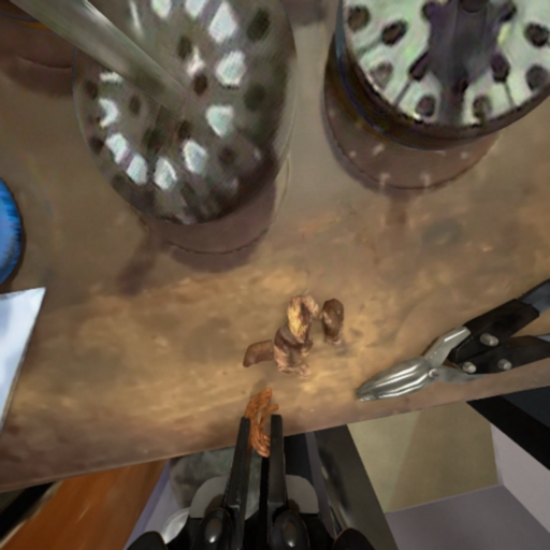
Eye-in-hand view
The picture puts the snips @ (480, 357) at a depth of 6 in.
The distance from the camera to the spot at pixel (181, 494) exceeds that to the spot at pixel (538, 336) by 15 in.
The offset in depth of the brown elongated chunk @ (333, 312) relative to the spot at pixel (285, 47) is 3 in.
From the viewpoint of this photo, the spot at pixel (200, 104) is 4 in away.
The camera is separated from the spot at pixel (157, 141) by 5 in.
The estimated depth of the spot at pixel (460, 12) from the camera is 4 in.
